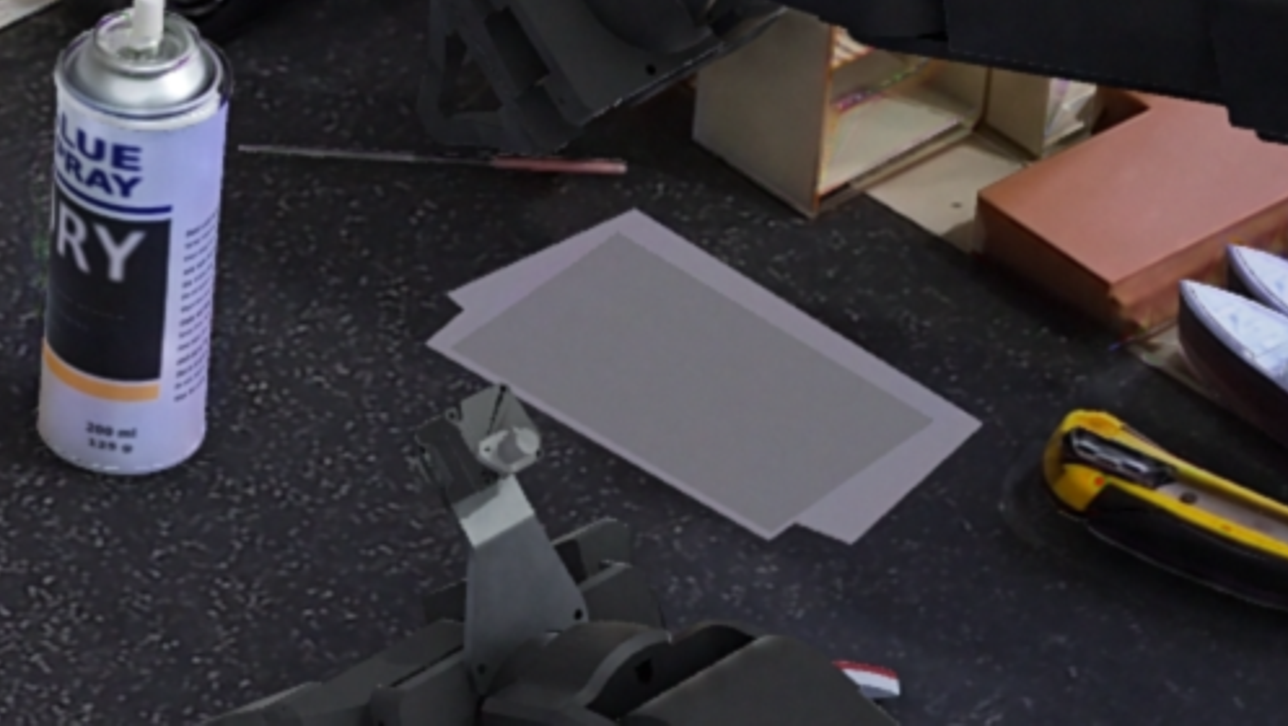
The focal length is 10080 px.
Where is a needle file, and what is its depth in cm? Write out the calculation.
Position in the image: (517, 159)
Edges: (239, 147), (626, 167)
Size in pixels = sqrt((626 - 239)**2 + (167 - 147)**2) = 388 px
Physical size ~ 13.0 cm
Depth = focal length * physical size / size in pixels = 10080 * 13.0 / 388 = 337.7 cm
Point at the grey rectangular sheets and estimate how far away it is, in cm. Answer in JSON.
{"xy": [776, 444], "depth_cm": 326.0}
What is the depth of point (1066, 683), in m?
3.169
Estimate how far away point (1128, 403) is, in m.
3.295
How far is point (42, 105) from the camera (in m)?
3.406
